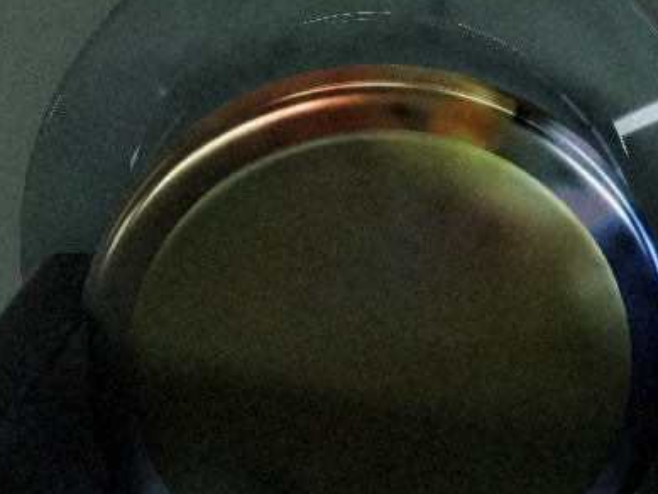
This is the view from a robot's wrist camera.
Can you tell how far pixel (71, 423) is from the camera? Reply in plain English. Somewhere near 9.1 cm.
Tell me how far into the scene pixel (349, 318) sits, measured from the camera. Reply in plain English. It's roughly 9.4 cm from the lens.
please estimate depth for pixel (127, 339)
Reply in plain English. Around 9.5 cm.
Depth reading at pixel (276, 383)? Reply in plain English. 9.6 cm.
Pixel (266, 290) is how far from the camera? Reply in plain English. Roughly 9.3 cm from the viewpoint.
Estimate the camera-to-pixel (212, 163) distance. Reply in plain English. Close to 9.1 cm.
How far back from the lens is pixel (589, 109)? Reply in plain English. It's roughly 11.0 cm from the lens.
